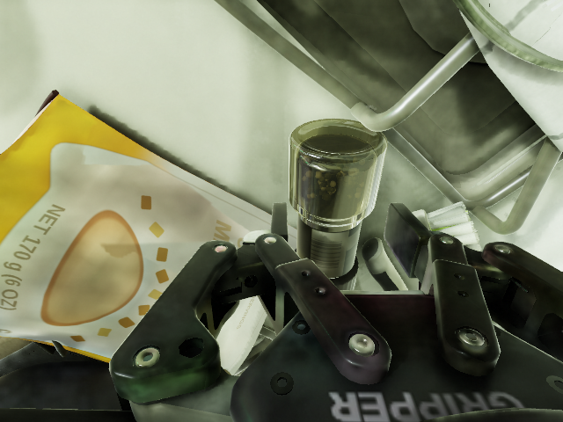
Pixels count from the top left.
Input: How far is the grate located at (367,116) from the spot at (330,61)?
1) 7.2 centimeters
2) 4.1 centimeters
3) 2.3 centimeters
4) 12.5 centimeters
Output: 2
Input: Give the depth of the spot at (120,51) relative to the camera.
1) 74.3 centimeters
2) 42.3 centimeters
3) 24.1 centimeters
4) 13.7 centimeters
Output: 4
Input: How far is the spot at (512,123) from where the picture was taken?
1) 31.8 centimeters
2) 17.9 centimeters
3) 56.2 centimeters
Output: 2
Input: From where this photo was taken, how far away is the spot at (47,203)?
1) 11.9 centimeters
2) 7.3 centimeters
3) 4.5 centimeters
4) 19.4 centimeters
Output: 1
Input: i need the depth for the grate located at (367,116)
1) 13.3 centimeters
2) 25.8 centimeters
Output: 1
